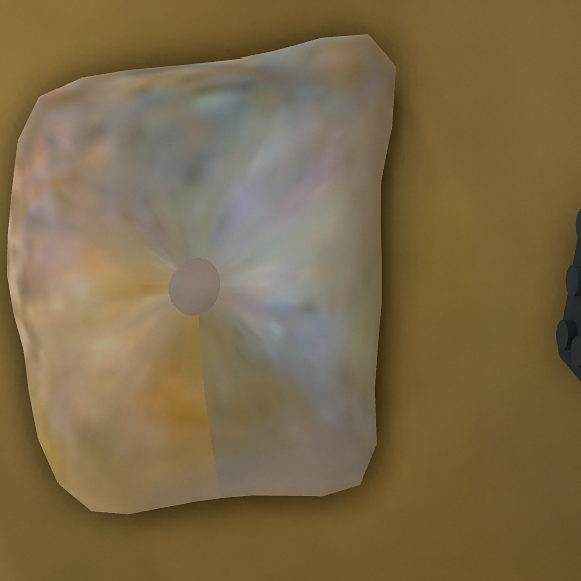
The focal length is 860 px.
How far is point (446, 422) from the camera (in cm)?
11.3
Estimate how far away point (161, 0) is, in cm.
11.3
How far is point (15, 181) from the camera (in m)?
0.10
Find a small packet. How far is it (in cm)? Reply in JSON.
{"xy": [148, 348], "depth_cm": 10.3}
